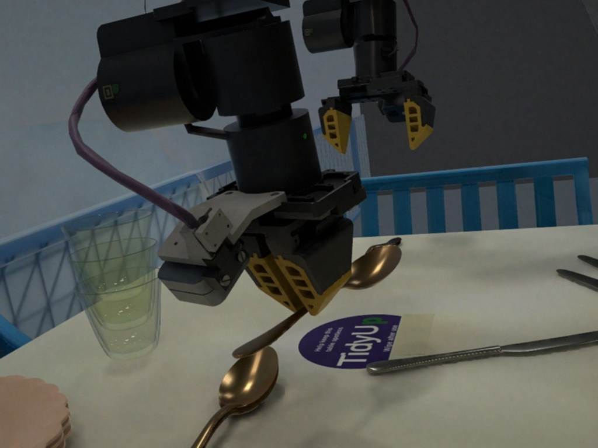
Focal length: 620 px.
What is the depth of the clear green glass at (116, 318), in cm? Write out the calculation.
Actual span ~ 6.7 cm
Edges: (90, 324), (160, 310)
Apparent span = sqrt((160 - 90)**2 + (324 - 310)**2) = 71 px
Depth = focal length * actual span / apparent span = 620 * 6.7 / 71 = 58.5 cm
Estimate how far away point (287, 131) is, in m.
0.380
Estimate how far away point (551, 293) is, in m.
0.629
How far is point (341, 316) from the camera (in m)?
0.643
